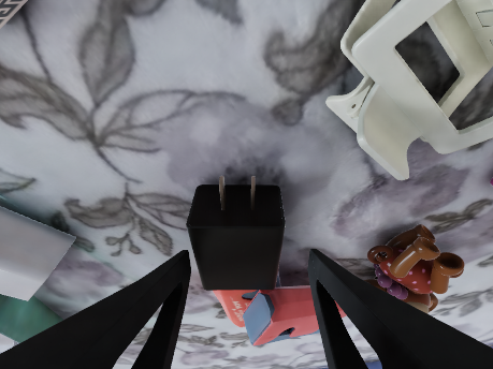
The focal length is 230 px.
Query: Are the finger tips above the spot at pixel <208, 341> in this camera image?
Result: yes
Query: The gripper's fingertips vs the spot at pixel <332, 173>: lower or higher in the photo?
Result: lower
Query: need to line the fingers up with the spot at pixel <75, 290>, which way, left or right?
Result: left
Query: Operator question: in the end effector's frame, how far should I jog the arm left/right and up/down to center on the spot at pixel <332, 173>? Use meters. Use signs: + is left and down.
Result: (-0.041, -0.040)
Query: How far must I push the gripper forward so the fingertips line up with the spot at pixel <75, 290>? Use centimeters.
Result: 4.4
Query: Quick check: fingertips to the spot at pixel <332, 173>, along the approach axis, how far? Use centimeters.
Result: 1.5
